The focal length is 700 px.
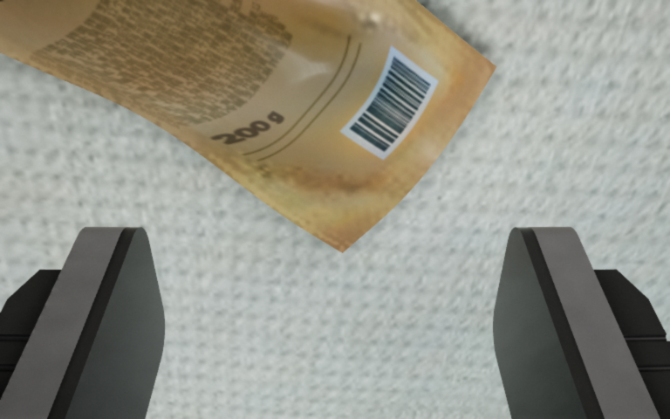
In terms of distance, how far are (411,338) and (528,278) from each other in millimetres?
246

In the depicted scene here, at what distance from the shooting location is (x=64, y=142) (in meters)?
0.259

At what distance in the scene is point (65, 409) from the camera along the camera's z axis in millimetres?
64

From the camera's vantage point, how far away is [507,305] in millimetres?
91

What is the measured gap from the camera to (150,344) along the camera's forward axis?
0.299 ft

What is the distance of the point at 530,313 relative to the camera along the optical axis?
80 mm

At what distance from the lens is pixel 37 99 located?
24.8cm

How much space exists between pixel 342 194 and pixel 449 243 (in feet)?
0.200

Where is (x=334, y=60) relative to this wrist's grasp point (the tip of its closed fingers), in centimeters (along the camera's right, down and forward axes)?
(0.1, -5.6, 11.9)

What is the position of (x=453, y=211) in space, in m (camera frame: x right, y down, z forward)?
(0.046, 0.001, 0.276)

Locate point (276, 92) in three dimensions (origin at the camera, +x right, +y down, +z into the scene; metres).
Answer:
(-0.018, -0.036, 0.215)

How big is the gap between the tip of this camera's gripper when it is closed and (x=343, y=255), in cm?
20.1

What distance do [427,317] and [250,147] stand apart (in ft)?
0.412

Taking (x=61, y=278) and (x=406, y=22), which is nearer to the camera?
(x=61, y=278)

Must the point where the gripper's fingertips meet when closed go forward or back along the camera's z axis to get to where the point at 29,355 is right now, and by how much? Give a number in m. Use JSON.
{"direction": "back", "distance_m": 0.021}

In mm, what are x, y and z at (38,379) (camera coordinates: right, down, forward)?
(-28, 16, 67)

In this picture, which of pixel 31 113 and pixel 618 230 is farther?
pixel 618 230

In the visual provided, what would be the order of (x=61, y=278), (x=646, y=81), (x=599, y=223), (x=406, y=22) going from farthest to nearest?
(x=599, y=223) → (x=646, y=81) → (x=406, y=22) → (x=61, y=278)

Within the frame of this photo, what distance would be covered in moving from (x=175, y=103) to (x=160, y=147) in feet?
0.124

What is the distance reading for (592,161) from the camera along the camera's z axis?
10.26 inches

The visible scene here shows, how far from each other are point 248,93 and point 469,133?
85mm

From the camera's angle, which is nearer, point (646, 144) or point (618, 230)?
point (646, 144)

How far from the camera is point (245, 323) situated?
317mm

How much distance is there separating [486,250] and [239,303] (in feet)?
0.357

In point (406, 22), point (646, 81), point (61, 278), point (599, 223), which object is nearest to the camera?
point (61, 278)

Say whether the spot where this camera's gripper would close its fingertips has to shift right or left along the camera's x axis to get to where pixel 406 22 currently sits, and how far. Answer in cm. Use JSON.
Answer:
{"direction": "right", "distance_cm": 2.3}

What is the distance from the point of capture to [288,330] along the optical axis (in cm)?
32.0
